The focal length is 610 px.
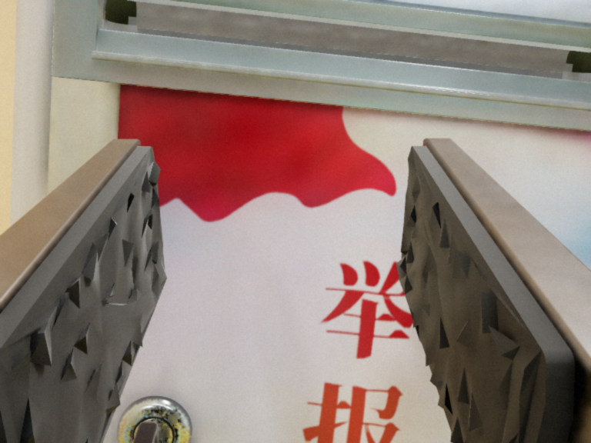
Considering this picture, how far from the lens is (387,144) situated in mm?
172

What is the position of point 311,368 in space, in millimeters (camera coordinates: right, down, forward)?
(5, 43, 180)

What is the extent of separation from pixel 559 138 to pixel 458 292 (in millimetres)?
133

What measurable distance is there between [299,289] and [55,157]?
0.076 meters

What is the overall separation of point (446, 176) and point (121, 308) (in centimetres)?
4.2

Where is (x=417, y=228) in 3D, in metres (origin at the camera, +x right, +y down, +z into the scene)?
(0.016, 0.001, 0.080)

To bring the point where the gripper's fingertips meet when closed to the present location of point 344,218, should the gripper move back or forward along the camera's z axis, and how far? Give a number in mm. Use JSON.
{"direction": "forward", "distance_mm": 82}

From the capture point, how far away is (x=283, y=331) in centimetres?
17.8

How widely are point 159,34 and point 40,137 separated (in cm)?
10.4

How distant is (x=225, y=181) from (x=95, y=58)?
0.154 feet

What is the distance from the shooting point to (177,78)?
0.533 ft

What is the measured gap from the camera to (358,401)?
0.600 ft

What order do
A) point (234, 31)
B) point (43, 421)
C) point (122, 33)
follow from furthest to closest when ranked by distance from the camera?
point (234, 31), point (122, 33), point (43, 421)

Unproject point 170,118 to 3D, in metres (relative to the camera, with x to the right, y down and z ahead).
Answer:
(-0.034, -0.028, 0.166)

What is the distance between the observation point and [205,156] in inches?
6.64

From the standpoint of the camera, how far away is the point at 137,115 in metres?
0.166

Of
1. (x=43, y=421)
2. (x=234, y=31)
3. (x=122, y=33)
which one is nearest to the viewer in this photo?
(x=43, y=421)

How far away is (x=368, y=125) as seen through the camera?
171 mm

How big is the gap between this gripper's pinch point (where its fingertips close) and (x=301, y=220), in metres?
0.082

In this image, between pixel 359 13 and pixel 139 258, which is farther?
pixel 359 13

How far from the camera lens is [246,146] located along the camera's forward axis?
0.169 metres

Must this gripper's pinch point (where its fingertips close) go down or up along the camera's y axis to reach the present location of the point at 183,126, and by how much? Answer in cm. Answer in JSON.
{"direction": "up", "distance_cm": 2.5}

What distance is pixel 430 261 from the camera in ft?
0.239

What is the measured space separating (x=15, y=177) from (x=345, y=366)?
11.1 centimetres

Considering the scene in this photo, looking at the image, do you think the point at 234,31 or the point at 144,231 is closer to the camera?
the point at 144,231

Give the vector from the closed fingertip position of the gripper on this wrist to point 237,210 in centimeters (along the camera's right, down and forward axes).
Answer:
(-1.4, -0.2, 8.0)

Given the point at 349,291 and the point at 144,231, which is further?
the point at 349,291
